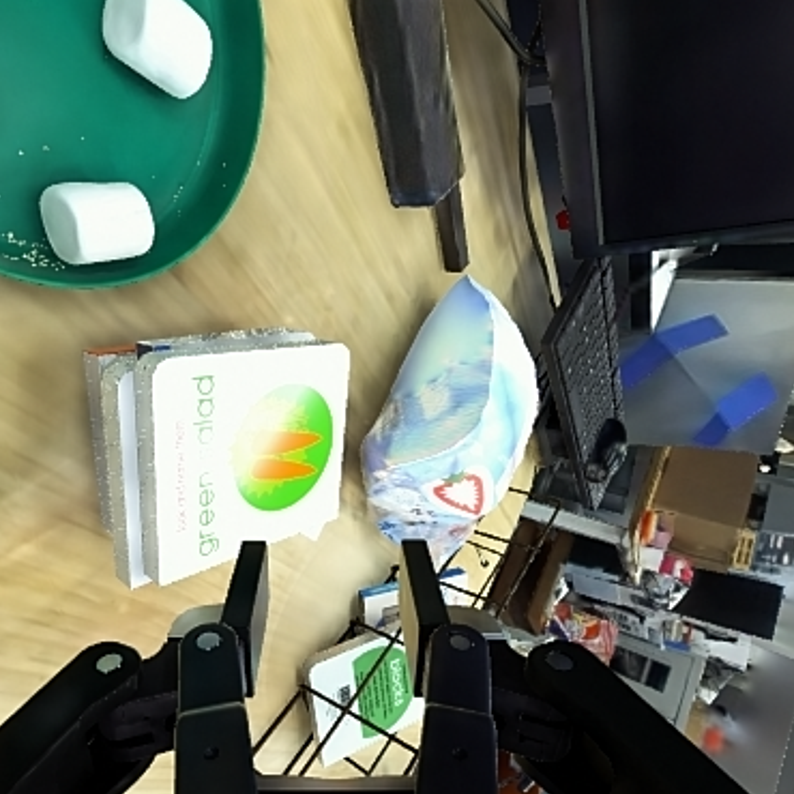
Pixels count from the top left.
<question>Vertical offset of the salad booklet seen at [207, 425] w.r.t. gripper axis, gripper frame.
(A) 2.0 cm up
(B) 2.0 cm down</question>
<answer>(A) 2.0 cm up</answer>
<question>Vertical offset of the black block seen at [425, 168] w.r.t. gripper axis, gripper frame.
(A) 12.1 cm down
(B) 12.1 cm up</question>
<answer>(B) 12.1 cm up</answer>
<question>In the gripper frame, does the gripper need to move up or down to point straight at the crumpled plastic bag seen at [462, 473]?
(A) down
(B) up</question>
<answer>(A) down</answer>
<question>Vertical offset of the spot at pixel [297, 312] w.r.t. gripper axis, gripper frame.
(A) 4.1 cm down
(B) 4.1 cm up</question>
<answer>(B) 4.1 cm up</answer>
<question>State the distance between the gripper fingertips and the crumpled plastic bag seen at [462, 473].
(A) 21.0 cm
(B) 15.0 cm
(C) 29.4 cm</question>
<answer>(A) 21.0 cm</answer>
